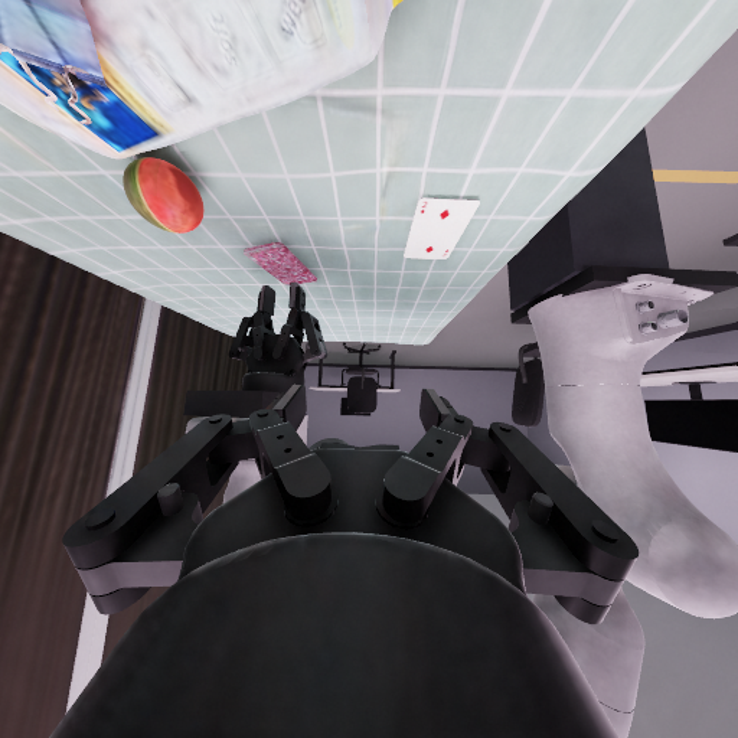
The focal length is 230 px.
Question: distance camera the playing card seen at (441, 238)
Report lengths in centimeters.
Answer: 25.6 cm

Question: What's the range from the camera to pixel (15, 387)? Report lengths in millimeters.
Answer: 374 mm

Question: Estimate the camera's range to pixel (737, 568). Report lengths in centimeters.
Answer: 21.8 cm

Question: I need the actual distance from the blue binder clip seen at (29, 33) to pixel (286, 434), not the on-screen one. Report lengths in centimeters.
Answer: 16.1 cm

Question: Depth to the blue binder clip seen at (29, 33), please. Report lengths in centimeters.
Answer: 7.7 cm

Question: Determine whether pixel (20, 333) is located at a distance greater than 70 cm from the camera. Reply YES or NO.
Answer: NO

